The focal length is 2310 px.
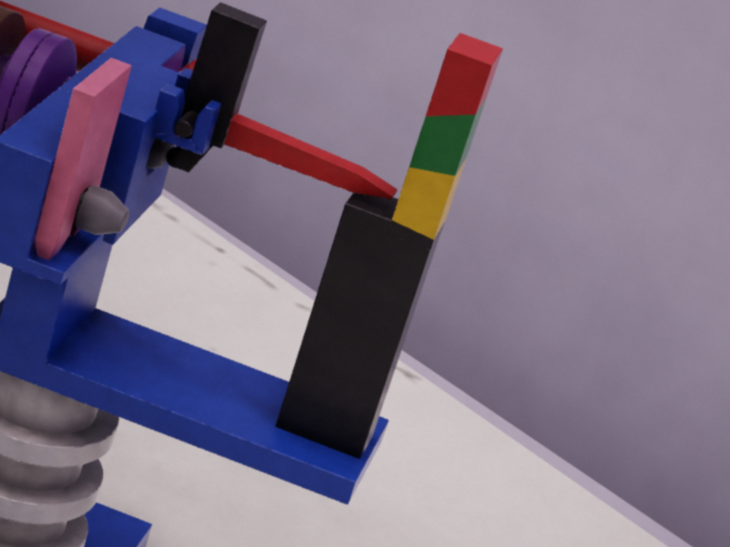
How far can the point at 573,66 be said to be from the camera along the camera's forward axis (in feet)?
3.096

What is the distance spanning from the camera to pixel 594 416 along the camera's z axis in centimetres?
96.3

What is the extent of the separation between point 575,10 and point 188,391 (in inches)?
13.41

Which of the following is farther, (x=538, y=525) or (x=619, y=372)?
(x=619, y=372)

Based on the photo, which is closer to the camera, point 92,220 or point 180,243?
point 92,220

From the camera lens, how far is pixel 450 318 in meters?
1.006

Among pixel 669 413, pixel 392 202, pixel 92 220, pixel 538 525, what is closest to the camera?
pixel 92 220

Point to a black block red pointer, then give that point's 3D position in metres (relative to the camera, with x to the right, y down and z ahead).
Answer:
[220,65], at (-0.039, -0.056, 0.626)

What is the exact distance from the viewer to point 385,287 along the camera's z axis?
63.3cm

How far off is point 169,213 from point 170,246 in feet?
0.104

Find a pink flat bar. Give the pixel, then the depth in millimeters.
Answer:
[77,135], 576 millimeters

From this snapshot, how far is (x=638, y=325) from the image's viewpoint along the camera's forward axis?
0.942m

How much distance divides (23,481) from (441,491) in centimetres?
22.1

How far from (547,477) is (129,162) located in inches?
12.39

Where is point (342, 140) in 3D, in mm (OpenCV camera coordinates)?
(-10, -60, 1032)

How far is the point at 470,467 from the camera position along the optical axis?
876mm

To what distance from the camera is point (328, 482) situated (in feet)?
2.114

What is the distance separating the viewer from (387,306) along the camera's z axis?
635 mm

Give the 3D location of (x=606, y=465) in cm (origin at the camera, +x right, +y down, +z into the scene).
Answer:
(10.1, 8.0, 96.3)
